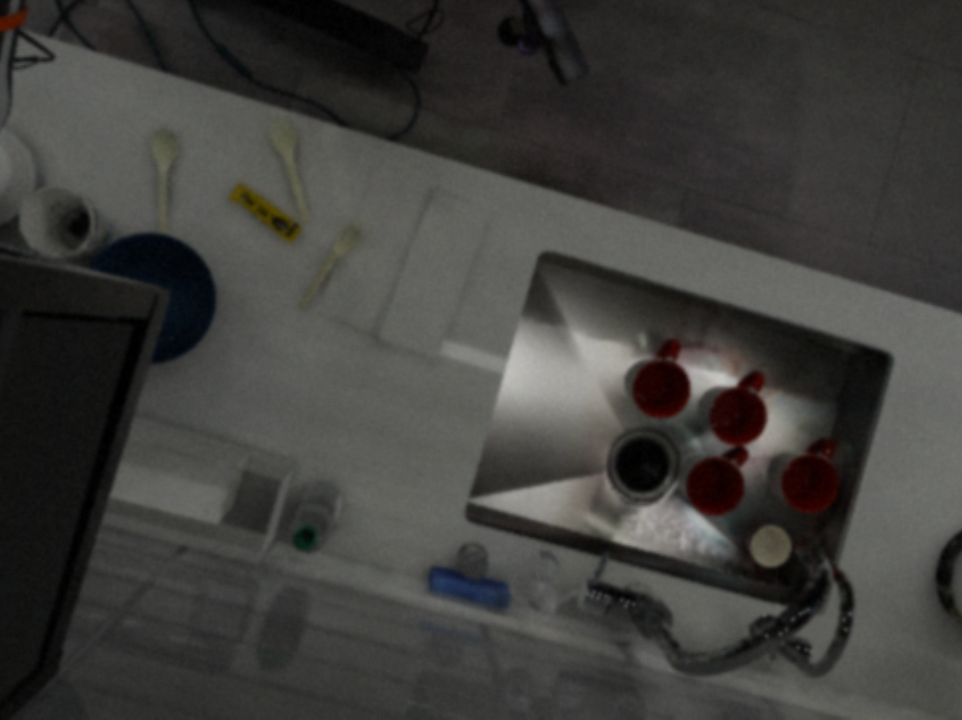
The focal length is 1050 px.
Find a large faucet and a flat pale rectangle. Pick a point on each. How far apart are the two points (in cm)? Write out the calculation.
Large faucet: at (742, 651), depth ≈ 118.0 cm
Flat pale rectangle: at (423, 270), depth ≈ 151.0 cm
Gap in the image plane ≈ 59.1 cm
Depth gap = 151.0 - 118.0 = 33.0 cm
Total distance = √(gap in the image plane² + depth gap²) = √(59.1² + 33.0²) = 67.7 cm
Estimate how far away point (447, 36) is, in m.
2.38
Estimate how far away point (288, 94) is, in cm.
233.3
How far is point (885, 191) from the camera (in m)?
2.49
